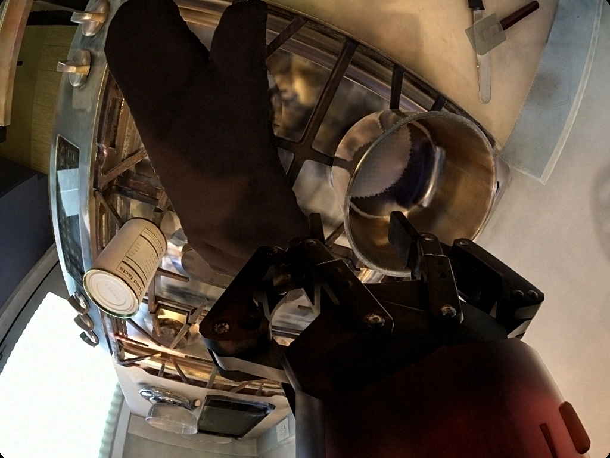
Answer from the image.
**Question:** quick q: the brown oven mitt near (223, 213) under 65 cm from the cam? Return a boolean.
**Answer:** true

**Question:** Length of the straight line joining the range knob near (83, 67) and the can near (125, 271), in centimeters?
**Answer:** Straight line: 25.8 cm.

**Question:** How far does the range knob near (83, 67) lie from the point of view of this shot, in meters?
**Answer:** Maybe 0.191 m.

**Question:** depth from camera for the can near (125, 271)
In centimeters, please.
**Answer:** Somewhere near 22.7 cm.

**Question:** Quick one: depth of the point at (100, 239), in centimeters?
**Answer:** Roughly 31.1 cm.

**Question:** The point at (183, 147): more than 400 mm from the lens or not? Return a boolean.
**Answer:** false

